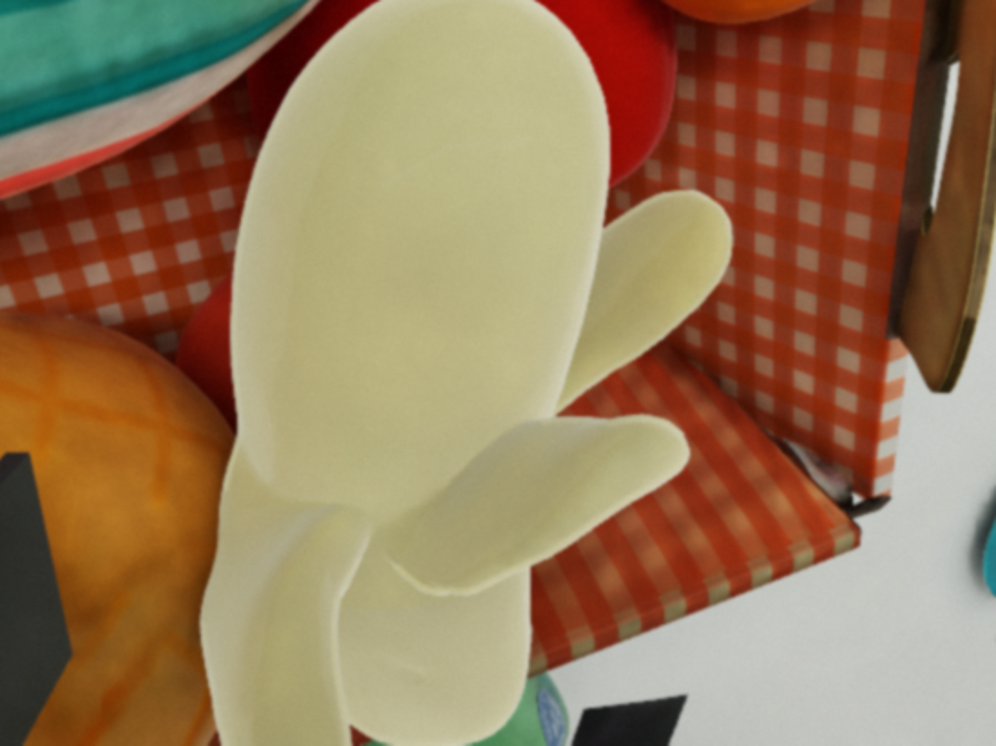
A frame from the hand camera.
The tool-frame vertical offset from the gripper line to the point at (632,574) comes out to 7 centimeters down.
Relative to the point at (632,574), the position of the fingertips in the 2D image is higher.
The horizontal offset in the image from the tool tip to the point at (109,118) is 5 centimeters to the left.
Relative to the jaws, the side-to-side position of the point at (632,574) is 3 centimeters to the right.
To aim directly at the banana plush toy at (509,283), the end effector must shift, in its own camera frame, up.
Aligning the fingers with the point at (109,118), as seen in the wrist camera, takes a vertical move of 3 centimeters up.
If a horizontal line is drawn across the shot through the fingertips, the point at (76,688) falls below it.
